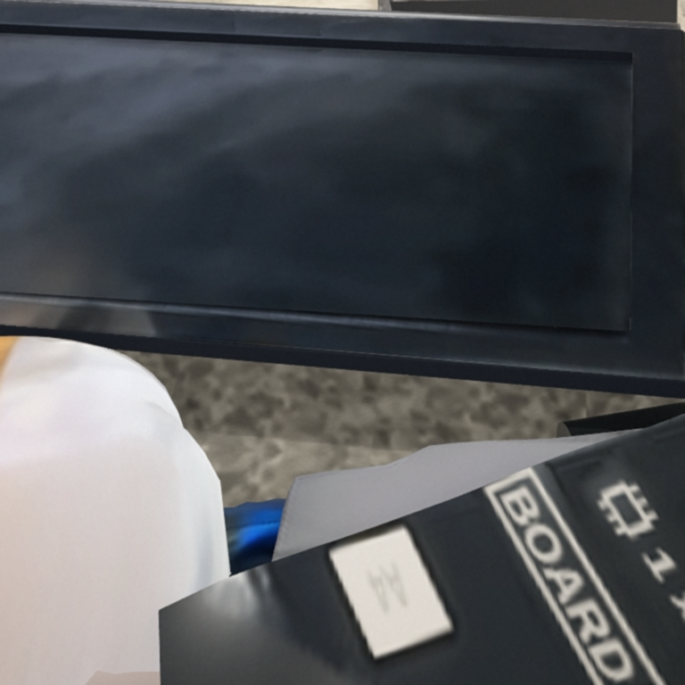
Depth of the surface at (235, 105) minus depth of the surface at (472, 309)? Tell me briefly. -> Roughly 13.2 cm farther from the camera.
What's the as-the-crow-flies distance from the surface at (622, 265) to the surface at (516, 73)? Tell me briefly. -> They're about 17.0 cm apart.
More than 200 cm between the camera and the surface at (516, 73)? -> no
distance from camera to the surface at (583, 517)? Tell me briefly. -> 71.0 cm or so.
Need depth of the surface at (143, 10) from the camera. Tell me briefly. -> Depth: 101.6 cm.
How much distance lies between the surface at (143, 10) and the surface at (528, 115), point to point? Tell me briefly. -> 23.7 cm
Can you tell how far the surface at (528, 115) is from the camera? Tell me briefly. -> Roughly 93.3 cm.
